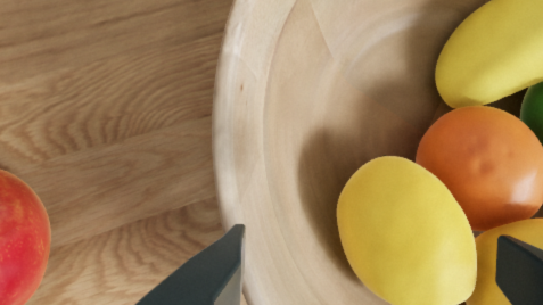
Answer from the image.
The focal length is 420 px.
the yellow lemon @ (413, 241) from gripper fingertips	67 mm
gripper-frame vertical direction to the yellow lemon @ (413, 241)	down
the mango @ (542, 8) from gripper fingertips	193 mm
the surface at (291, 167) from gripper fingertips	93 mm
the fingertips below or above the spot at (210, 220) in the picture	below
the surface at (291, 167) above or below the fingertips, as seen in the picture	above
